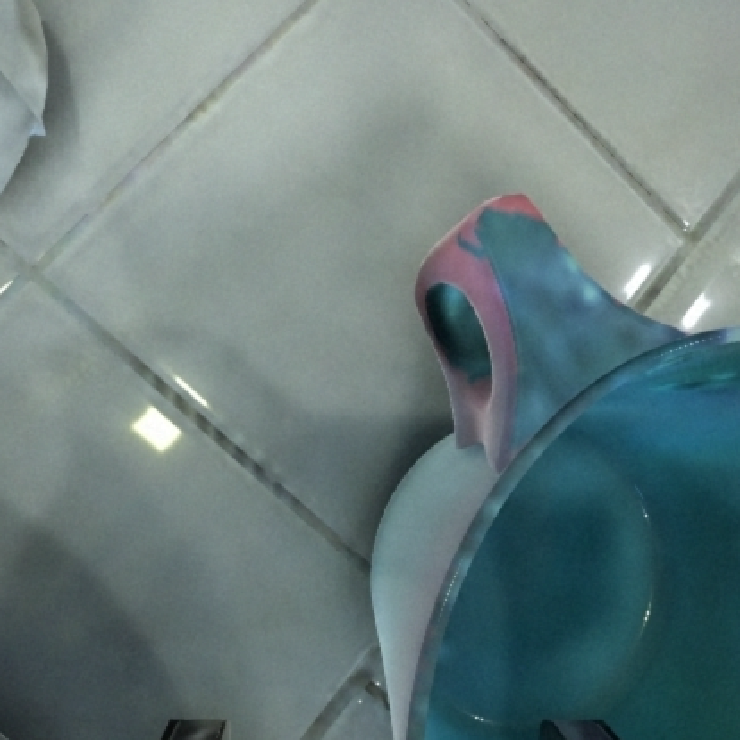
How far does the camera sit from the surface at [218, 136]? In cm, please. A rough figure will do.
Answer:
12 cm
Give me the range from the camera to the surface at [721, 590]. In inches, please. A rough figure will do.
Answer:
5 in
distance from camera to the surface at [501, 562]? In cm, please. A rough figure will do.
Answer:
13 cm
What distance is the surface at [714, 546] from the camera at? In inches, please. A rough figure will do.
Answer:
5 in
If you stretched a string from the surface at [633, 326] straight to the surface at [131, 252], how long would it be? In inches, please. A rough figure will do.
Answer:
4 in
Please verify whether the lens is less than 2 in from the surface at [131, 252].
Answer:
no
